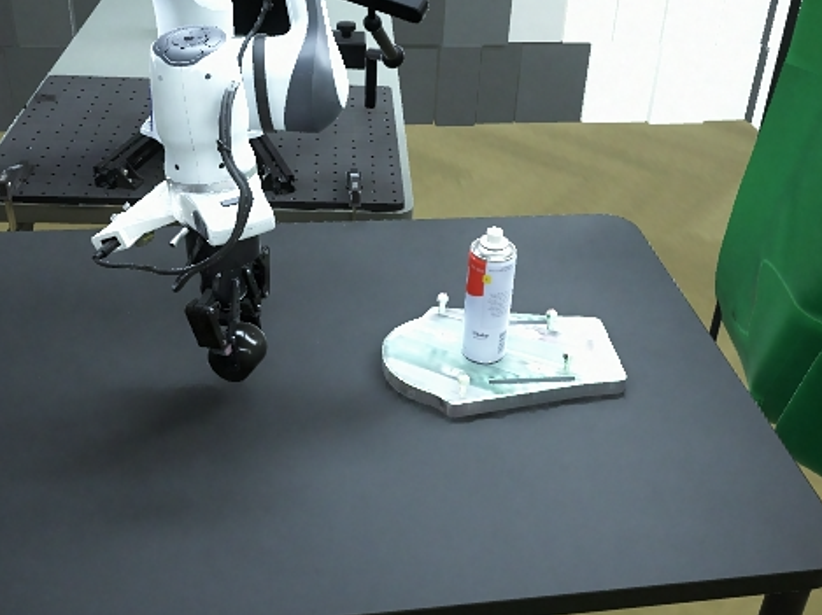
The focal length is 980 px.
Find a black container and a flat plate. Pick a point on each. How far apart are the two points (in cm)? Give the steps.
Black container: at (246, 346), depth: about 104.3 cm
Flat plate: at (538, 361), depth: about 114.5 cm
Gap across the image: about 32.3 cm
Depth gap = 114.5 - 104.3 = 10.2 cm
Total distance = sqrt(gap across the image^2 + depth gap^2) = sqrt(32.3^2 + 10.2^2) = 33.9 cm
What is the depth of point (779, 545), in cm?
95.0
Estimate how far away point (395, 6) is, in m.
1.363
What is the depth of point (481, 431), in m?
1.065
